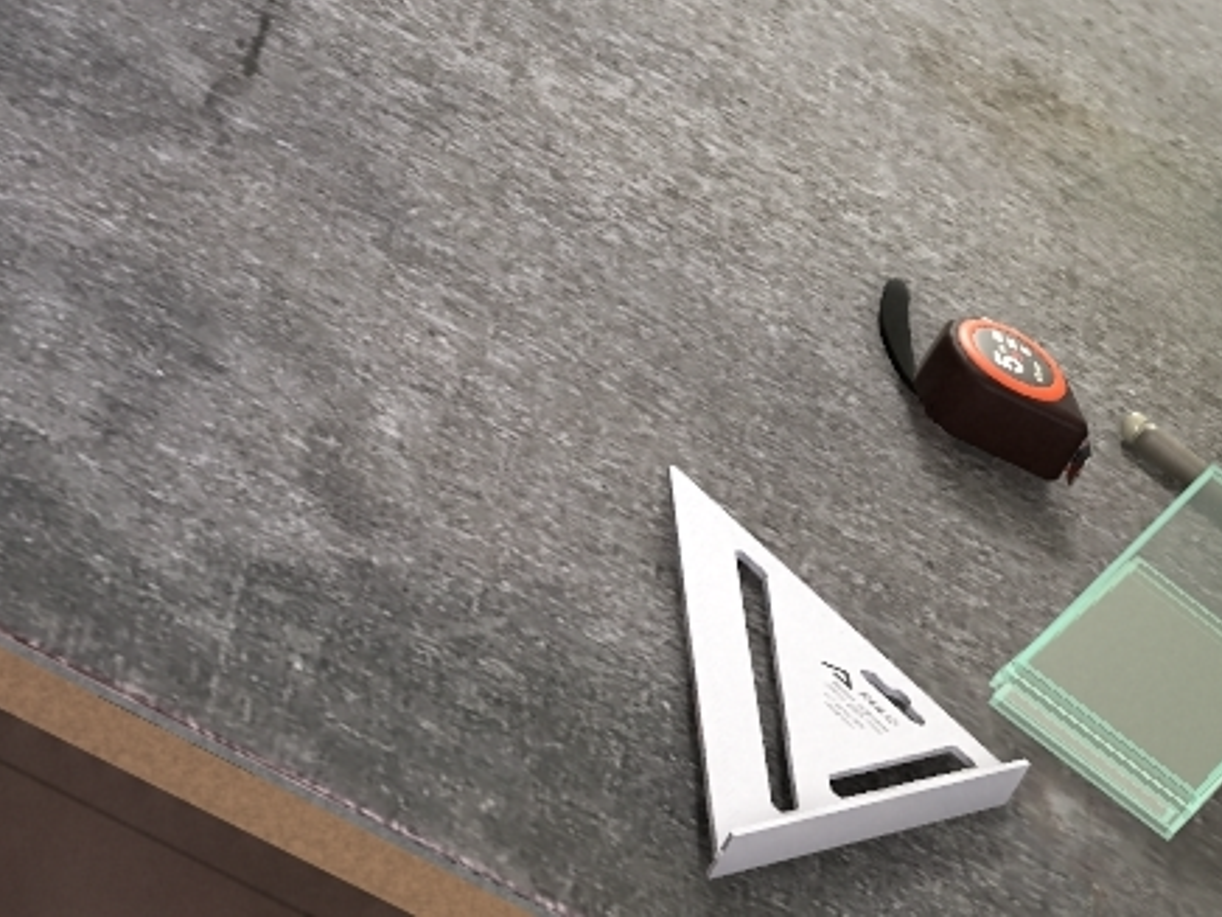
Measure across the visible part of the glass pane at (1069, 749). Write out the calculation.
Physical span: about 8.6 cm
Opposite edges: (995, 693), (1176, 830)
Span in the image = sqrt((1176 - 995)^2 + (830 - 693)^2) = 227 px
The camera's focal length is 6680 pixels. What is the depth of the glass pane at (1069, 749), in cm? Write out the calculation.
Distance from the camera = focal length * physical span / span in the image = 6680 * 8.6 / 227 = 253.1 cm
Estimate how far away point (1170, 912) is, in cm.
248.3
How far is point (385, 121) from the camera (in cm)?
267.9
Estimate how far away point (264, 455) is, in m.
2.408
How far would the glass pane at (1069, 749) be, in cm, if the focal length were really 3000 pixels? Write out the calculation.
Distance from the camera = focal length * physical span / span in the image = 3000 * 8.6 / 227 = 113.7 cm
